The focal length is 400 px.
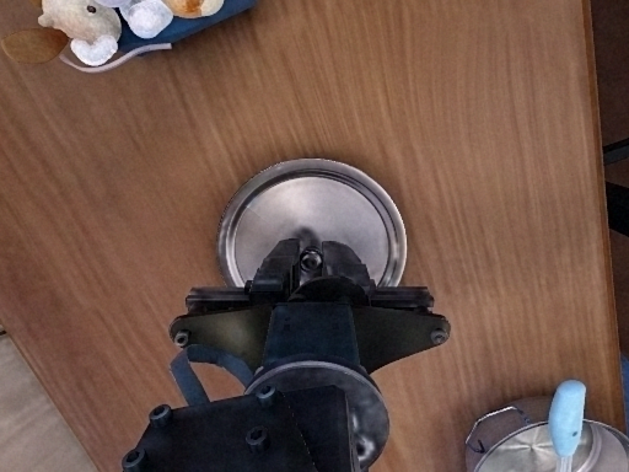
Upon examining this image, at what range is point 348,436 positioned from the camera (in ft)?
0.271

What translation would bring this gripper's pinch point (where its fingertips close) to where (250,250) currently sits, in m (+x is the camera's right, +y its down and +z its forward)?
(-0.032, -0.006, 0.001)

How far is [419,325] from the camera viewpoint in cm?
14.5

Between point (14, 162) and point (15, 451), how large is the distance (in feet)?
0.540

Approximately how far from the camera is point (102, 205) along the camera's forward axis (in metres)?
0.220

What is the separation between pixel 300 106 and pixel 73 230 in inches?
5.68

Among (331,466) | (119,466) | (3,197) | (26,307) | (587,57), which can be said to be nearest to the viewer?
(331,466)

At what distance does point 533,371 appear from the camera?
0.252 metres

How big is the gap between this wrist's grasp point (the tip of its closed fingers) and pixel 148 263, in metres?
0.097

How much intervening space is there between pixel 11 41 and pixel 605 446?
37.7 centimetres

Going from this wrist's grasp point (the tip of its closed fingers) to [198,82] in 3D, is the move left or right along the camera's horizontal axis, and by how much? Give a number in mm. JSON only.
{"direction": "left", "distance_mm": 56}

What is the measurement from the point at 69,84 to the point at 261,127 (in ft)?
0.318

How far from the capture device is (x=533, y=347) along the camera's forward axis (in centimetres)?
24.6

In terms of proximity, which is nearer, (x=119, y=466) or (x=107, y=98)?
(x=107, y=98)

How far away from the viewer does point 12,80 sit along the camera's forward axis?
20.0 centimetres

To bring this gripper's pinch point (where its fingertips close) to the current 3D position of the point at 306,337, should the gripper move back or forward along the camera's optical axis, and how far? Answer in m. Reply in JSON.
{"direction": "back", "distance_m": 0.084}

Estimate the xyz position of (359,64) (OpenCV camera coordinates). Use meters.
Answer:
(0.022, -0.083, 0.195)

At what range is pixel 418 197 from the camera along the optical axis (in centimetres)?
21.6

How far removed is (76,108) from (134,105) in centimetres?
3.0

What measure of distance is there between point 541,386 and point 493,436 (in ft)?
0.149

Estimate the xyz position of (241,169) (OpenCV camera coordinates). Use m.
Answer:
(-0.039, -0.035, 0.213)

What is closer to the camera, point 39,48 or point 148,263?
point 39,48

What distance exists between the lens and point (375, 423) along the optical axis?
102mm

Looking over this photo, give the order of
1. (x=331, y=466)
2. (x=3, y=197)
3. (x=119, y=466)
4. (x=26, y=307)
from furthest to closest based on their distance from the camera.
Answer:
(x=119, y=466), (x=26, y=307), (x=3, y=197), (x=331, y=466)

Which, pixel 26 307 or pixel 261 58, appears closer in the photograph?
pixel 261 58

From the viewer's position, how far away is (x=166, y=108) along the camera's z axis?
20.3 centimetres

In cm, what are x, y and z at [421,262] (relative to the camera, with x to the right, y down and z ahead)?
(6.1, 1.5, 22.9)
